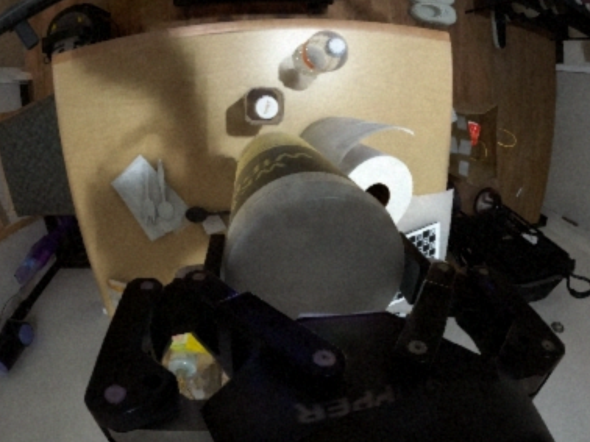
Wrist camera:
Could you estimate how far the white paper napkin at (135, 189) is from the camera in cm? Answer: 61.3 centimetres
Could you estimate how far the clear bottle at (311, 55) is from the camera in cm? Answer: 42.3 centimetres
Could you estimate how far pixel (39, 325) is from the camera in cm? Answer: 95.0 centimetres
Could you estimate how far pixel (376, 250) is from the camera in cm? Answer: 13.5 centimetres
